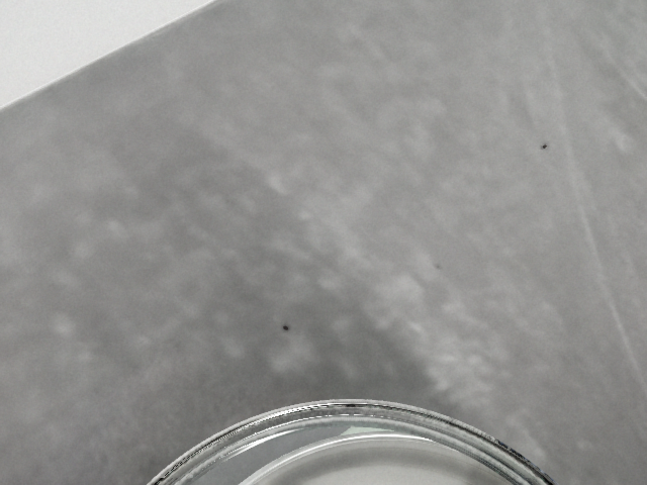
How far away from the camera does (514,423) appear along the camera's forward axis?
368 mm

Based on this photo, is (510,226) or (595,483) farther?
(510,226)

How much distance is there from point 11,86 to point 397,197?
31.1 centimetres

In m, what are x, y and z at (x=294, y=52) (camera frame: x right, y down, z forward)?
(-0.023, -0.152, 0.528)

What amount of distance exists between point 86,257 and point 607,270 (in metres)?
0.334

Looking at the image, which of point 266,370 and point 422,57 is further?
point 422,57

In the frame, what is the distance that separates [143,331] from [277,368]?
87 millimetres

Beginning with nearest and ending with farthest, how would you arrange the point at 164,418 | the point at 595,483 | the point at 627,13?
the point at 595,483
the point at 164,418
the point at 627,13

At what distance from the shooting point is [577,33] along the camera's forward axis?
1.728 feet

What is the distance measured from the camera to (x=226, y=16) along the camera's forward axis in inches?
21.78

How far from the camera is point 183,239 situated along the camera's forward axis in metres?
0.439

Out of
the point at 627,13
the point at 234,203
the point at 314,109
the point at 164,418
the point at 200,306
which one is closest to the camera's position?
the point at 164,418

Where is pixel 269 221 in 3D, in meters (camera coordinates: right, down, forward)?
(-0.036, -0.014, 0.444)

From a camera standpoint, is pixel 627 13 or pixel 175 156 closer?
pixel 175 156

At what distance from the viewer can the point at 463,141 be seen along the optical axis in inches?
18.65

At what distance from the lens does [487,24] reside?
0.536 m

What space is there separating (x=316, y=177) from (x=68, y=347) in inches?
7.68

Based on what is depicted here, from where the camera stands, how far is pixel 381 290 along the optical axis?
41.4 cm

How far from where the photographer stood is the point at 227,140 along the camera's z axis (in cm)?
48.3

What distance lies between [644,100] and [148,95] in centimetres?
37.1

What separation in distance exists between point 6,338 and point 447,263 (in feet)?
0.910

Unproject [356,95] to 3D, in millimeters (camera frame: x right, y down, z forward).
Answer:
(25, -111, 501)

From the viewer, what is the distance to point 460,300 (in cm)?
40.8
